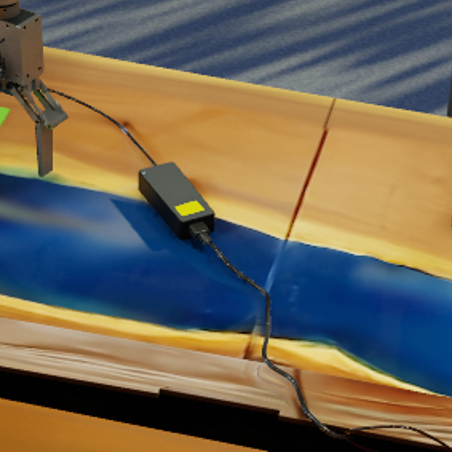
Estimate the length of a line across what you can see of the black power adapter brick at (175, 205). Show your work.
Real span ≈ 5.7 cm
Endpoints: (161, 217), (196, 189)
Span in pixels = √((196 − 161)² + (217 − 189)²) = 45 px
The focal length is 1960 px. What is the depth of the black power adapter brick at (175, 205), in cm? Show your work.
Depth = focal length × real span / span in pixels = 1960 × 5.7 / 45 = 248.3 cm
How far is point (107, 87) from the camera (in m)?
2.718
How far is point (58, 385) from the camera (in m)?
2.346
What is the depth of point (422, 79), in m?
4.061
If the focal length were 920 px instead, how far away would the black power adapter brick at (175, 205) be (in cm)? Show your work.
Depth = focal length × real span / span in pixels = 920 × 5.7 / 45 = 116.5 cm
